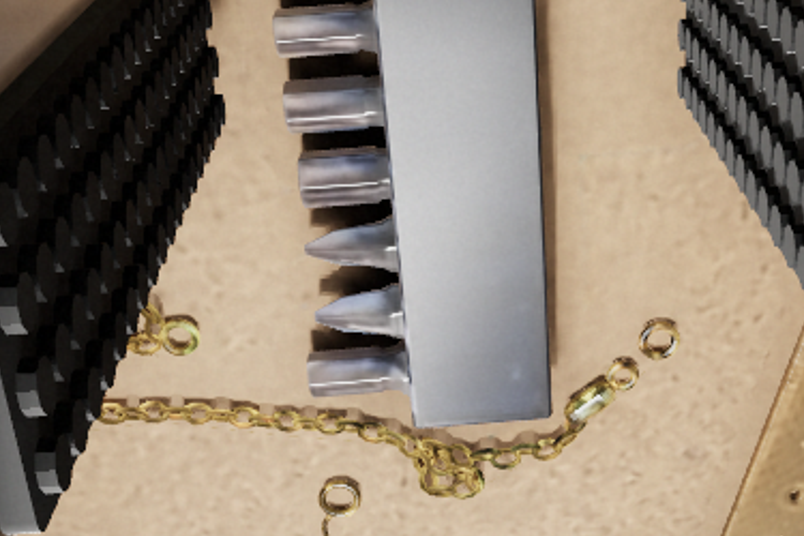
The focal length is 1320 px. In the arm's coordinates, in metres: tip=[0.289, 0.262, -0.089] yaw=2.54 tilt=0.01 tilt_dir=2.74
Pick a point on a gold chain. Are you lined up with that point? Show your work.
Gold chain: pixel (594, 402)
Spot straight below the gripper: (445, 2)
Error right in the picture ≈ 0.015 m
Error up in the picture ≈ -0.052 m
Picture right, in the arm's axes = (cos(yaw), sin(yaw)) = (cos(2.54), sin(2.54)) = (-0.824, 0.566)
Picture up, in the arm's axes = (-sin(yaw), cos(yaw)) = (-0.566, -0.824)
Move = error right × picture right + error up × picture up = 0.015 × (-0.824, 0.566) + (-0.052) × (-0.566, -0.824) = (0.017, 0.051) m
New position = tip + move = (0.289, 0.262) + (0.017, 0.051) = (0.306, 0.313) m
Distance to move = √(0.017² + 0.051²) = 0.054 m
Lined up (within 0.02 m)? 0.054 ≥ 0.02, so no
